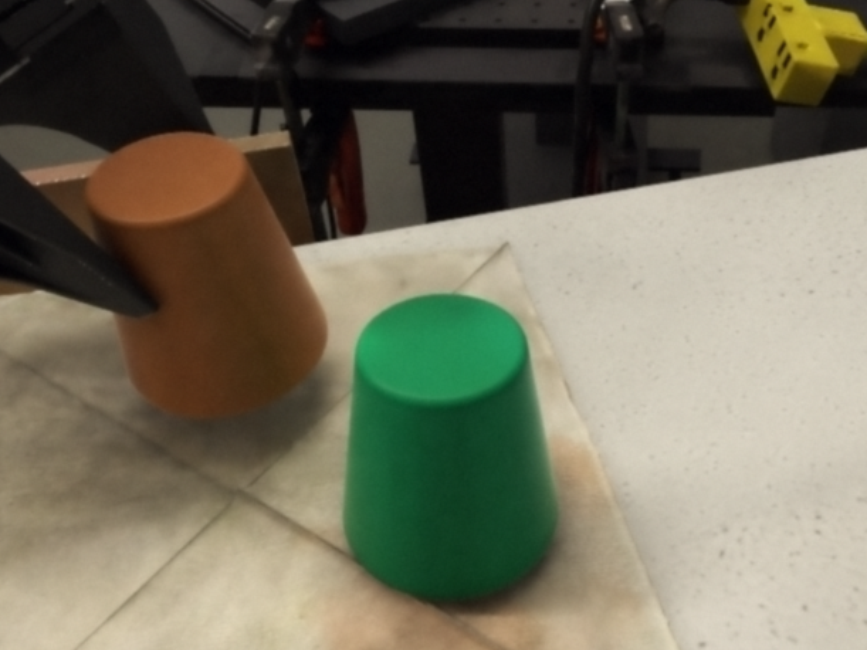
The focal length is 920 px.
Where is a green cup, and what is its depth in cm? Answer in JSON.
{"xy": [484, 491], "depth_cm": 28.3}
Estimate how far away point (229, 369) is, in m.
0.325
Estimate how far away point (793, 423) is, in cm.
36.8
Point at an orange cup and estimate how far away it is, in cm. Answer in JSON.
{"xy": [193, 352], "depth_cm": 31.7}
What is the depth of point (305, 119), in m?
2.162
